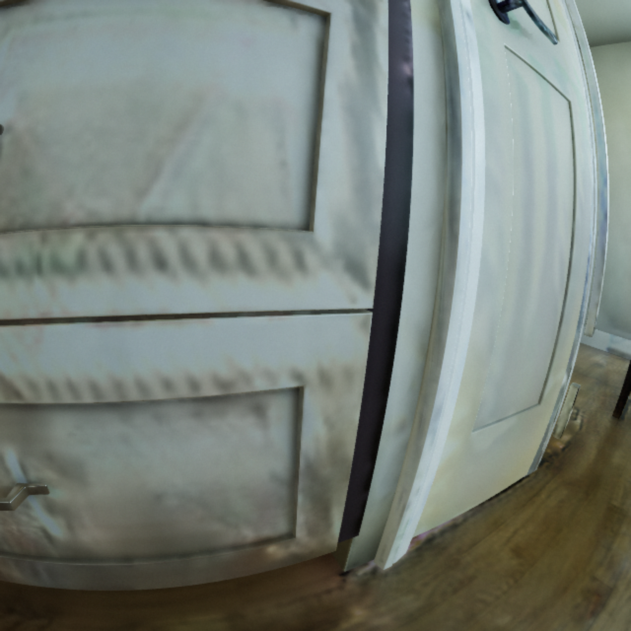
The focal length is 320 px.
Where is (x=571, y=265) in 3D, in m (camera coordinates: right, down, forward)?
(0.455, -0.089, 0.436)

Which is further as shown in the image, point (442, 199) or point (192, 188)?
point (442, 199)

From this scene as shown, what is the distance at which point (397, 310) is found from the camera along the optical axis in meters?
0.283

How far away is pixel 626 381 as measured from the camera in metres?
0.747

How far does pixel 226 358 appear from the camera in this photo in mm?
206

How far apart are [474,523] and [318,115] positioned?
0.677m

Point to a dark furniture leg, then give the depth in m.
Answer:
[619,409], 0.762 m

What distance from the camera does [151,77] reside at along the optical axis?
5.71 inches

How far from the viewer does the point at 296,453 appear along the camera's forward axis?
0.850ft

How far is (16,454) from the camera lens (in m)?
0.153

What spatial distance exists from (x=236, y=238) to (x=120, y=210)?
0.076 meters

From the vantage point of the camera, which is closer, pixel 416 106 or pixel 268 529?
pixel 416 106

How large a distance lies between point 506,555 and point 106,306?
66.3cm

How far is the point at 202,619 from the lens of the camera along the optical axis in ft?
0.893

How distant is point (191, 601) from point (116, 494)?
0.912ft

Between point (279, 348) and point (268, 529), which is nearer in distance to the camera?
point (279, 348)

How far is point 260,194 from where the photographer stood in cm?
19.7

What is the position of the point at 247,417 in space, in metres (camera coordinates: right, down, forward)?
(-0.052, 0.078, 0.232)
